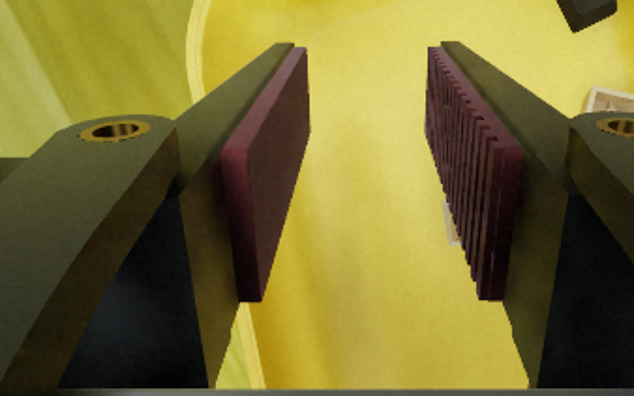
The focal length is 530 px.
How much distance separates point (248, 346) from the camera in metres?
0.161

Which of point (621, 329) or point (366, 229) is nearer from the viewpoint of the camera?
point (621, 329)

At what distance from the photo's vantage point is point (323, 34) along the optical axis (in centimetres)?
21.1

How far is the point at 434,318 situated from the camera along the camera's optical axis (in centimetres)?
20.5

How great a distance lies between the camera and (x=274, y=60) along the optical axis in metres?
0.103

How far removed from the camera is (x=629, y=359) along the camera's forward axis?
5.0cm

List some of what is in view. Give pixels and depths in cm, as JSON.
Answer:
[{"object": "black key cap", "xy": [588, 8], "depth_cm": 17.9}]

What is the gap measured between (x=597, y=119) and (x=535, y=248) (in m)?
0.014

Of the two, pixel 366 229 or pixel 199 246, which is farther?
pixel 366 229

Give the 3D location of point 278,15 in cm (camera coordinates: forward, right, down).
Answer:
(19.7, -1.4, -6.9)

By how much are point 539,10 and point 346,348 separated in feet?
0.496

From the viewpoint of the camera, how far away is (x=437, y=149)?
0.342ft

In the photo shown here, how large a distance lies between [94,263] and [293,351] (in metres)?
0.159

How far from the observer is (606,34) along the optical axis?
185mm

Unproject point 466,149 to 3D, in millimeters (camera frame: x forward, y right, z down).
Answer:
(76, 22, -7)

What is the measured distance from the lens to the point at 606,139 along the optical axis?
43 millimetres
